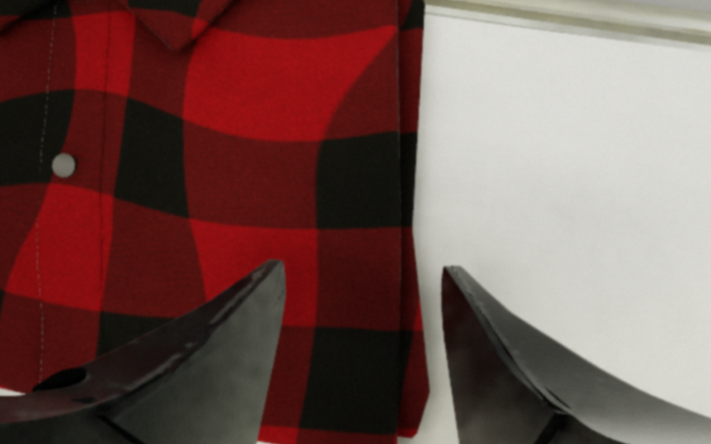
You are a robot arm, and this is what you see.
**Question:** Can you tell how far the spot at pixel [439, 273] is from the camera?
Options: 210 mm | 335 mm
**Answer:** 210 mm

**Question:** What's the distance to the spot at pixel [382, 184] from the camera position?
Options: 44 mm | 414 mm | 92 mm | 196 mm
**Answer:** 196 mm

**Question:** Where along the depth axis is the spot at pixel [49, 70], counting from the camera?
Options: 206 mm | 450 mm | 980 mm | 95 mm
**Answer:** 206 mm

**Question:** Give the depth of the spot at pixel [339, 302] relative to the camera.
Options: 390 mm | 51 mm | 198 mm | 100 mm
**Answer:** 198 mm

